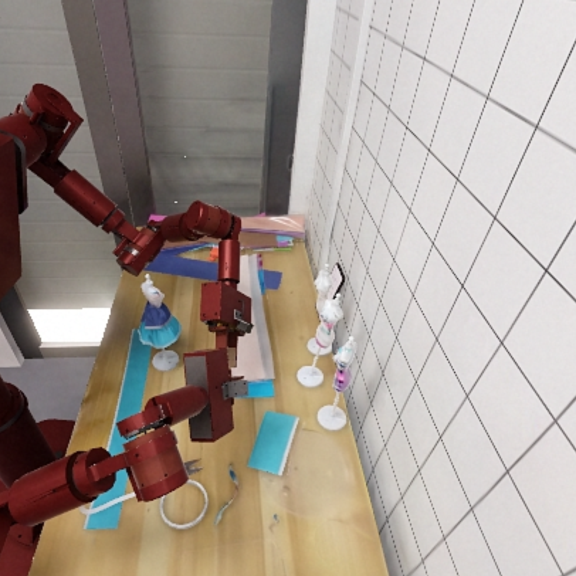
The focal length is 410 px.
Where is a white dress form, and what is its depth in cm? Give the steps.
Pixel: (165, 331)
Endpoints: (140, 321), (181, 325)
Span in the image = sqrt((181 - 140)^2 + (325 - 321)^2) = 41 px
Physical span ≈ 9.1 cm
Distance = focal length * physical span / span in the image = 410 * 9.1 / 41 = 91.0 cm
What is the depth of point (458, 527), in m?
0.55
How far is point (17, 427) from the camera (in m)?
0.94
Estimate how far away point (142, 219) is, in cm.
153.0
